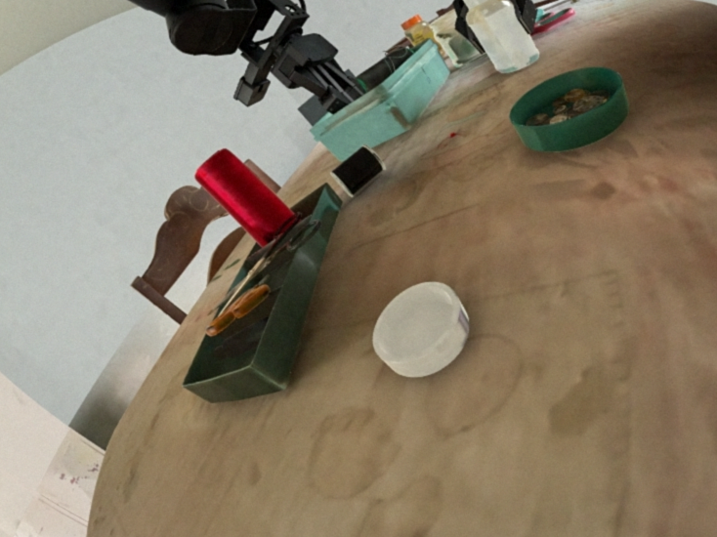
What's the distance from my viewpoint to the point at (239, 172)?

The depth is 30 cm.

Kindly provide the distance between the orange handled scissors located at (228, 316) and the black thread spool located at (370, 165).

20 cm

whether the translucent bottle located at (512, 42) is farther from the viewer than the teal box located at (422, 72)
Reply YES or NO.

NO

What's the depth to the black thread spool located at (370, 165)?

33 cm, roughly.

Answer this for the image: the red thread cone located at (231, 184) closer to the camera than the orange handled scissors located at (228, 316)? Reply YES or NO.

NO

